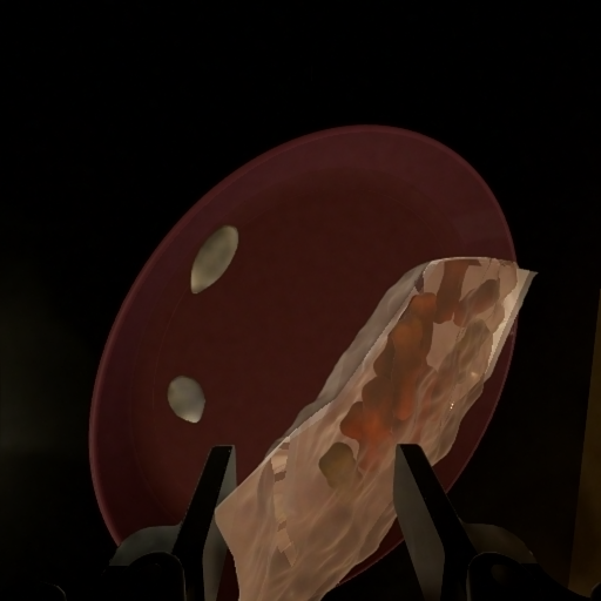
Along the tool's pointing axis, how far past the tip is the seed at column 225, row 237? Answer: approximately 15 mm
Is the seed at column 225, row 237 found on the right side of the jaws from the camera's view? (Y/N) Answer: N
